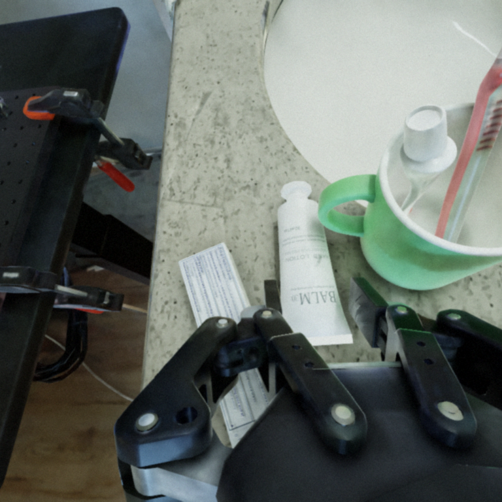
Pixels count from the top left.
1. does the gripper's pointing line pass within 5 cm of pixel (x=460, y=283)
no
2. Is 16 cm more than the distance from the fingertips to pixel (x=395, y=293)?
yes
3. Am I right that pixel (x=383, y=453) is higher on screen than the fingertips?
no
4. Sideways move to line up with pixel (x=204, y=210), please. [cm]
left: 7.5 cm
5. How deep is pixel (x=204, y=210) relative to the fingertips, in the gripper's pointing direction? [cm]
approximately 8.7 cm
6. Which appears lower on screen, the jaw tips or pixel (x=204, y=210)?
the jaw tips
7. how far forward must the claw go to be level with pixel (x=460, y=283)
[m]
approximately 0.020 m
